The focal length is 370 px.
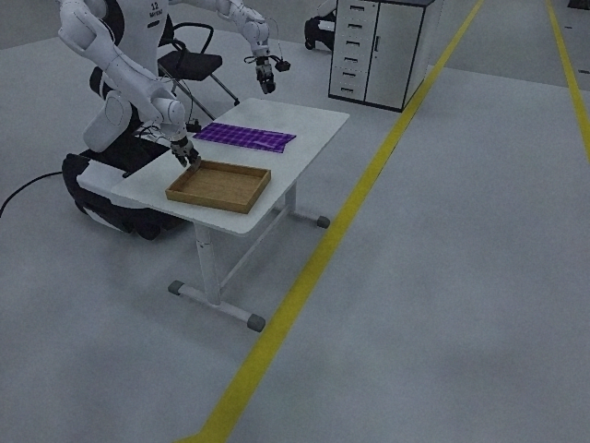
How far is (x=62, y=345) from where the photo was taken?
1.525 metres

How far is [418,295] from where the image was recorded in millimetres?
1789

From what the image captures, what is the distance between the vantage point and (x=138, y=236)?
2049mm

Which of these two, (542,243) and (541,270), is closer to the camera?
(541,270)

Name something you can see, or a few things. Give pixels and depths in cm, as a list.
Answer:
- box (205, 183): 135.2 cm

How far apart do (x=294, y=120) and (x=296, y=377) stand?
1153 mm

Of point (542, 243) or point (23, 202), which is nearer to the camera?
point (542, 243)

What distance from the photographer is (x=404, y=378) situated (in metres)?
1.462

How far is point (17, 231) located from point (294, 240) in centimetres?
155.3

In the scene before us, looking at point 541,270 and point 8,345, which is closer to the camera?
point 8,345

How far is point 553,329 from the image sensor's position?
1662mm

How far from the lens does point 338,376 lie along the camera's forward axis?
1.462 metres

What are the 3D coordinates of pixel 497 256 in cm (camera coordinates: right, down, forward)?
(111.8, 19.1, 202.1)

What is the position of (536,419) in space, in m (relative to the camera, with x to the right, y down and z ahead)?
(0.894, 0.734, 1.357)

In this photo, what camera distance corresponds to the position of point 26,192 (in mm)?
2333

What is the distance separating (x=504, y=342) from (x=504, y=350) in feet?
0.129

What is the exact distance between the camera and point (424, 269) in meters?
1.928

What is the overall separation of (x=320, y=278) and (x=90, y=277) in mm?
1141
